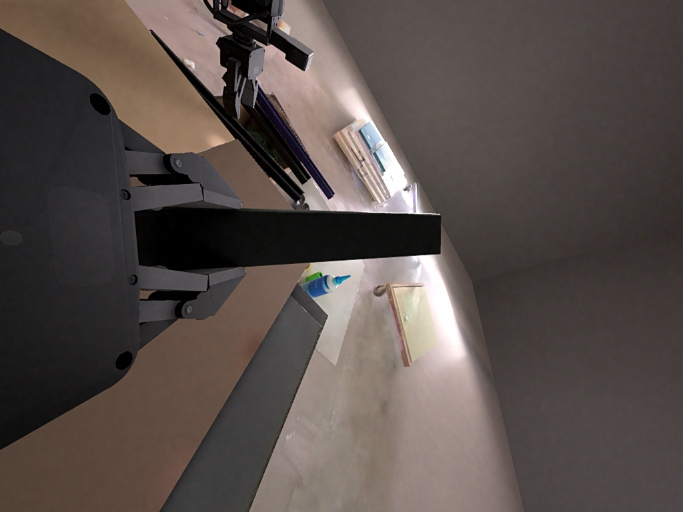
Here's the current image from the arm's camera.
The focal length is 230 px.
- Determine whether the blue glue bottle at pixel (324, 287) is positioned at a distance of less than 45 cm from the camera.
- Nope
- Tell me how much more distant the point at (314, 369) is than the dark purple profile at pixel (296, 148). [centimeters]
- The gap is 93.6 cm.
- Please report the distance between the lens and the point at (237, 229). [centimeters]
- The camera is 15.0 cm from the point at (237, 229).
